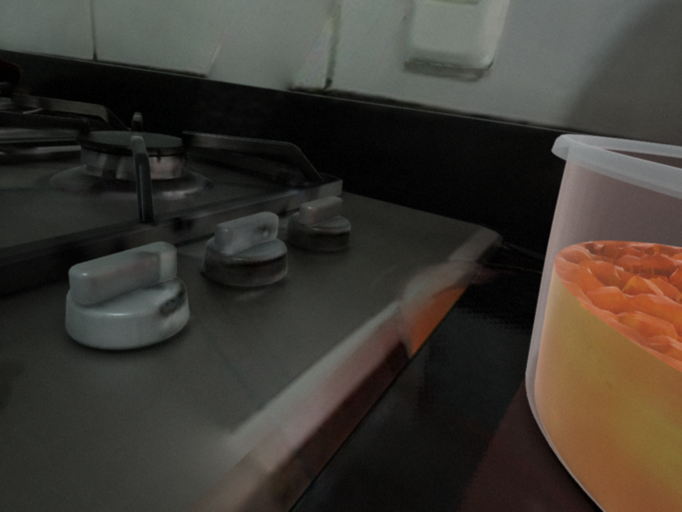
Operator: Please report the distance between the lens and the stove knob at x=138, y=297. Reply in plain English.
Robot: I'd estimate 14.2 centimetres.
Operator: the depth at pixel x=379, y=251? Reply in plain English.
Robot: Estimated at 25.3 centimetres.
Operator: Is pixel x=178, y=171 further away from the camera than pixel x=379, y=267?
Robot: Yes.
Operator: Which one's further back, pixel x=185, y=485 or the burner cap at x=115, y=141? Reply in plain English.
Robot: The burner cap at x=115, y=141 is the farther one.
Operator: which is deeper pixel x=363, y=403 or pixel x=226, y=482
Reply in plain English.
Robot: Pixel x=363, y=403 is more distant.
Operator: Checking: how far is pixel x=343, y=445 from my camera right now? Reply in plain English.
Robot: I'd estimate 12.3 centimetres.
